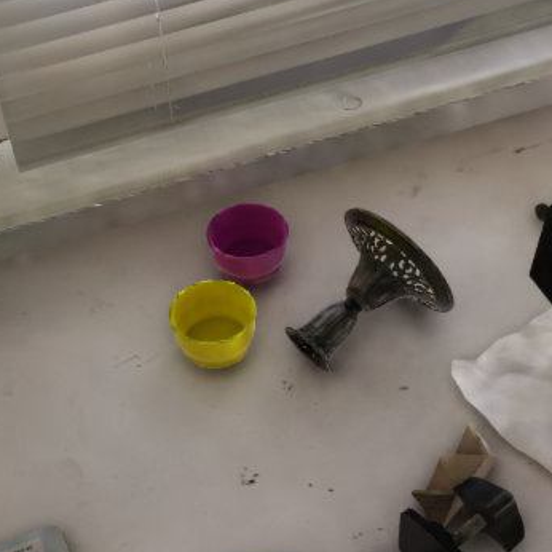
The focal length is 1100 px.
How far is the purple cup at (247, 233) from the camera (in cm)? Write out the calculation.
Real span ≈ 6.2 cm
Endpoints: (239, 204), (262, 282)
Span in pixels = √((262 − 239)² + (282 − 204)²) = 81 px
Distance = focal length × real span / span in pixels = 1100 × 6.2 / 81 = 84.2 cm
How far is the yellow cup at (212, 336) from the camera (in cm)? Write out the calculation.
Real span ≈ 6.1 cm
Endpoints: (212, 281), (212, 368)
Span in pixels = 368 − 281 = 87 px
Distance = focal length × real span / span in pixels = 1100 × 6.1 / 87 = 77.1 cm
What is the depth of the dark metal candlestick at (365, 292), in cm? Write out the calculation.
Real span ≈ 10.8 cm
Endpoints: (304, 354), (416, 243)
Span in pixels = √((416 − 304)² + (354 − 243)²) = 158 px
Distance = focal length × real span / span in pixels = 1100 × 10.8 / 158 = 75.2 cm
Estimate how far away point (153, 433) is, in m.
0.725
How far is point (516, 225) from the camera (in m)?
0.809
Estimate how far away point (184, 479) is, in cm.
69.6
